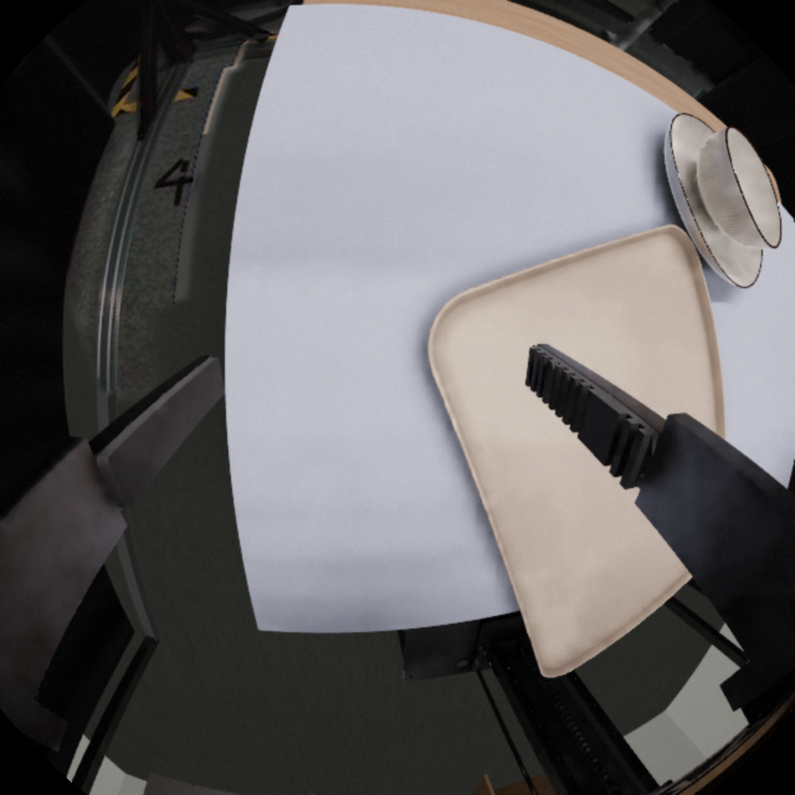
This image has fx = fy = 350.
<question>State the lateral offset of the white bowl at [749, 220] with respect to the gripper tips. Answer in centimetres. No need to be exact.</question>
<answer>Just about 29 centimetres right.</answer>
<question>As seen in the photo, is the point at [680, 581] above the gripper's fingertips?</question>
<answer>No.</answer>
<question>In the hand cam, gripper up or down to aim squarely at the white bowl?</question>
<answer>Move the hand up.</answer>
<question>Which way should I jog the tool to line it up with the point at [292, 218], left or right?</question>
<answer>Left, I think.</answer>
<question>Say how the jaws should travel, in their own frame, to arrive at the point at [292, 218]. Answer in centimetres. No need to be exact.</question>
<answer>The TCP reaches the point at [292, 218] after a tool-frame translation of 5 centimetres left, 5 centimetres up and 11 centimetres forward.</answer>
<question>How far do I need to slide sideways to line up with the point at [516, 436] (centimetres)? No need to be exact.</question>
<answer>Looks like 9 centimetres right.</answer>
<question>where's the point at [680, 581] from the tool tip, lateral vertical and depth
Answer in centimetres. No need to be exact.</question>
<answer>Go 33 centimetres right, 27 centimetres down and 4 centimetres forward.</answer>
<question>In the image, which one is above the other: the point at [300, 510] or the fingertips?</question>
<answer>The fingertips appear above the point at [300, 510] in the image.</answer>
